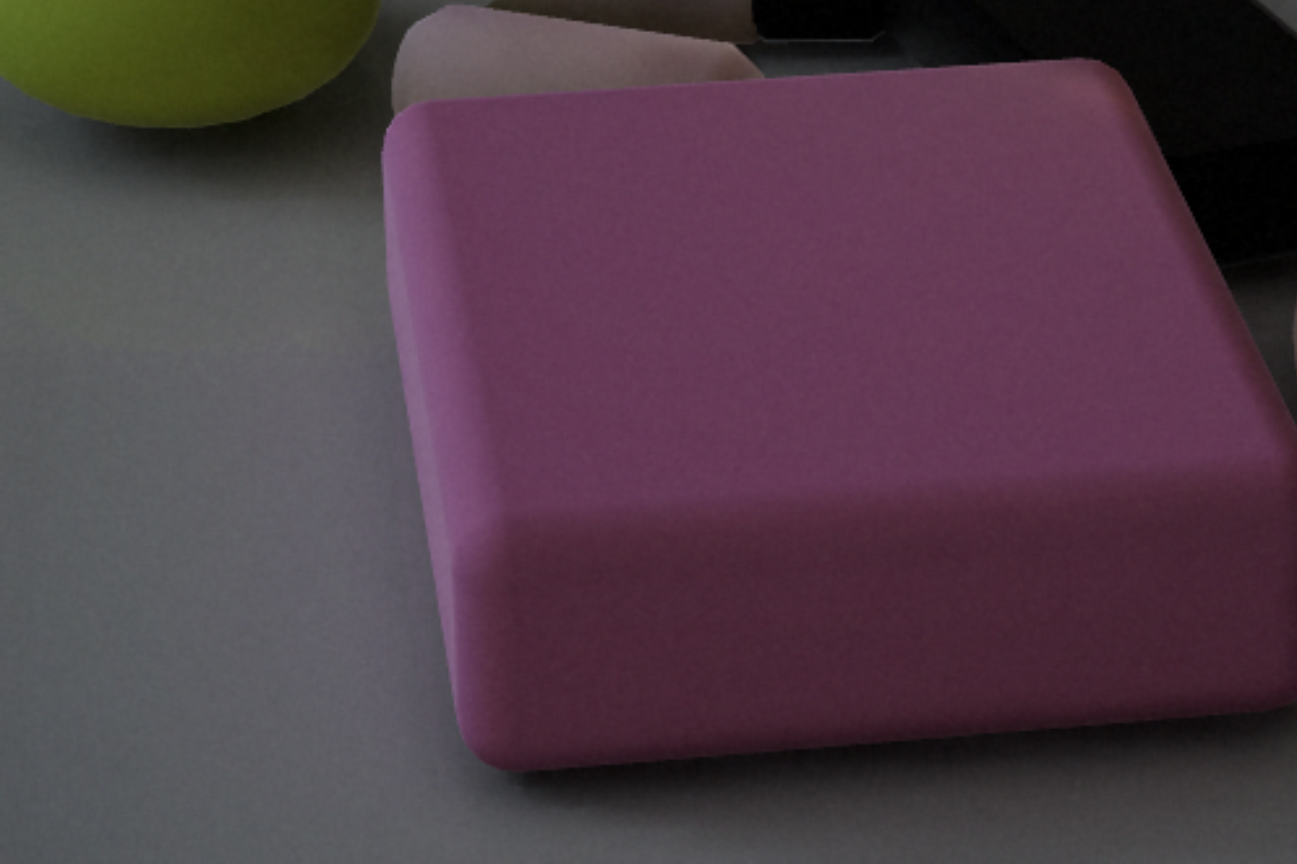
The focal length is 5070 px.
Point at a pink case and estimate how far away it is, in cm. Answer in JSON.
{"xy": [820, 523], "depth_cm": 50.8}
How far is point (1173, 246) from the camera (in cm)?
56.0
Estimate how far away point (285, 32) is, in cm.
64.1
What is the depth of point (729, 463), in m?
0.515
